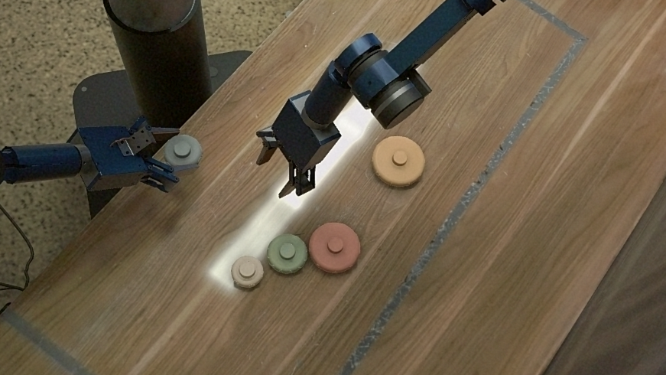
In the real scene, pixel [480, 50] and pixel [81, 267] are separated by 0.8 metres, point to point.
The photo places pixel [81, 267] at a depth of 1.2 metres.
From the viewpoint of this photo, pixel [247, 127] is 1.3 metres away.
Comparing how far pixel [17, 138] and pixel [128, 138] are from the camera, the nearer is pixel [128, 138].
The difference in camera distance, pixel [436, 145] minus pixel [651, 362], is 0.6 metres.
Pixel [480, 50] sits 1.4 metres from the camera.
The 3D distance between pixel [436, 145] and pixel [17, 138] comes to 1.4 metres.
